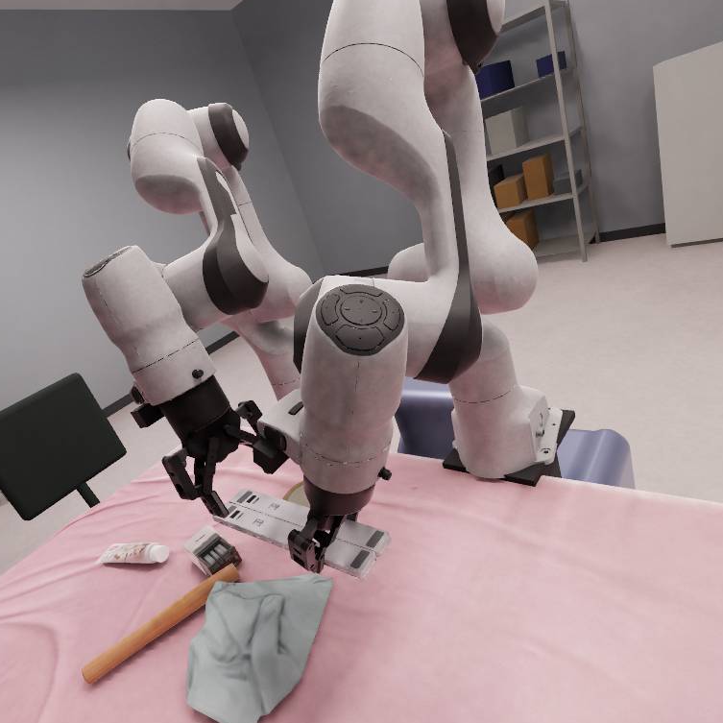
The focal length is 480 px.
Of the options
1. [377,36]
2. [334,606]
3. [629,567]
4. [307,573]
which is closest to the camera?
[377,36]

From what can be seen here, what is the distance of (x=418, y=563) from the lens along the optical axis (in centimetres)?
70.7

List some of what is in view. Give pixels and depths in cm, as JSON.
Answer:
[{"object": "chair", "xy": [53, 465], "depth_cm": 163.7}, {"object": "cloth", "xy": [263, 657], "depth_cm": 62.2}, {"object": "white floral squeeze tube", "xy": [135, 556], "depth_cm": 90.0}, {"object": "wooden rolling pin", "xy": [229, 574], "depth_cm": 78.0}]

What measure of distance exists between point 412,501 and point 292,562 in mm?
221

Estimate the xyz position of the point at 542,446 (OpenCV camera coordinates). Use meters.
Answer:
(0.309, 0.146, 0.826)

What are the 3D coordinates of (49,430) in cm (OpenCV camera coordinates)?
(-104.8, 23.3, 162.8)

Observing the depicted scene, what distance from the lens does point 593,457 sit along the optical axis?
1269 mm

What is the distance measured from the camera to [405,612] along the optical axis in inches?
25.21

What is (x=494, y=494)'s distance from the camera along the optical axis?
78.3 cm

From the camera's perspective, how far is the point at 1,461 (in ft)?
5.006

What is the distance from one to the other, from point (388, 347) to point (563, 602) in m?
0.437

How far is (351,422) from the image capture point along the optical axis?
0.386 meters

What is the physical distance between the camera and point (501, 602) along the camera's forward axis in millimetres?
609

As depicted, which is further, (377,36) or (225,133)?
(225,133)

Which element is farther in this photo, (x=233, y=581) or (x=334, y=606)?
(x=233, y=581)

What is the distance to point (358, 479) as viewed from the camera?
437 millimetres

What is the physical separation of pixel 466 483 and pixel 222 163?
716 mm

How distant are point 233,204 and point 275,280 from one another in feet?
1.038
